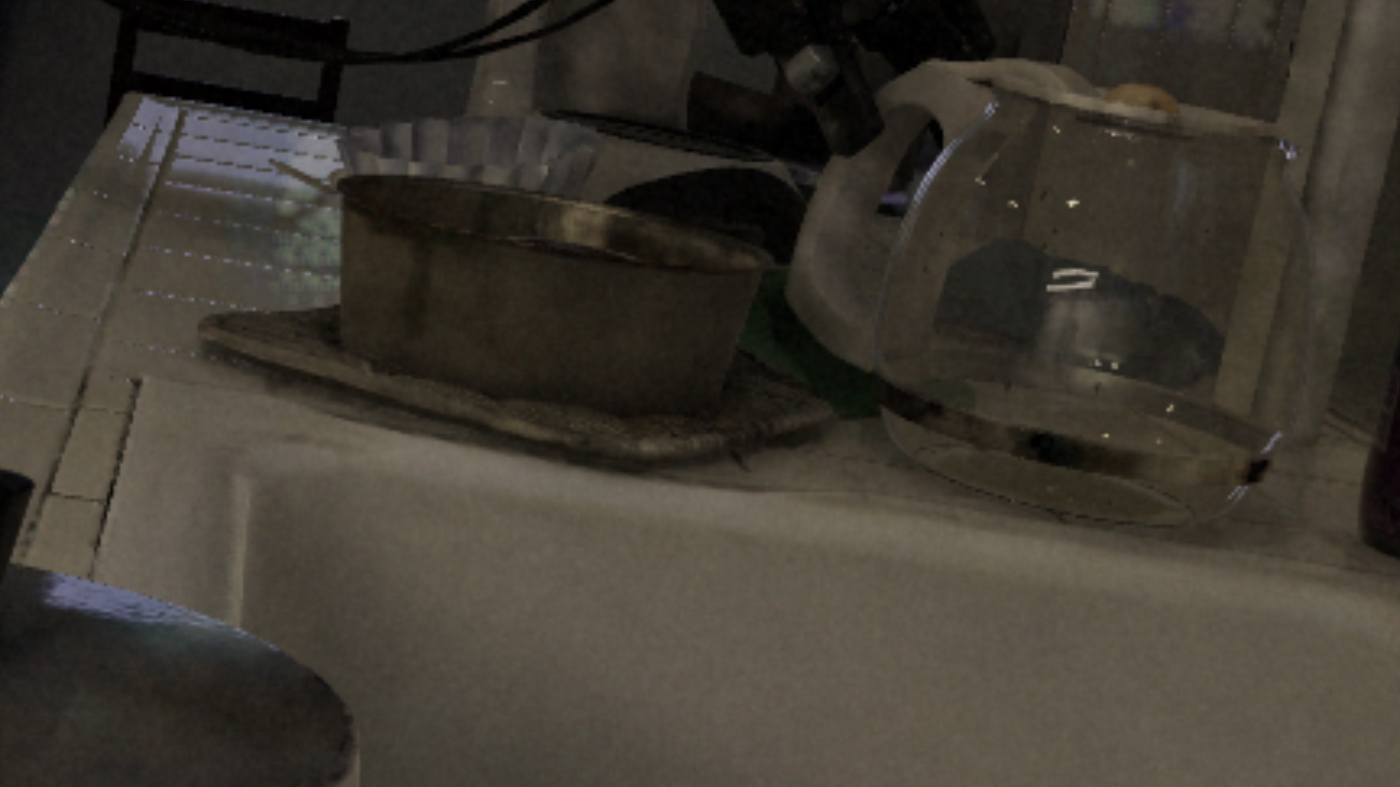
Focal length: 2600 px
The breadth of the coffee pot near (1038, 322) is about 14.3 cm.
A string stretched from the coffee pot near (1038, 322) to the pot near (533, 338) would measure 17.0 cm.
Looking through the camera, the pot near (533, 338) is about 87.2 cm away.
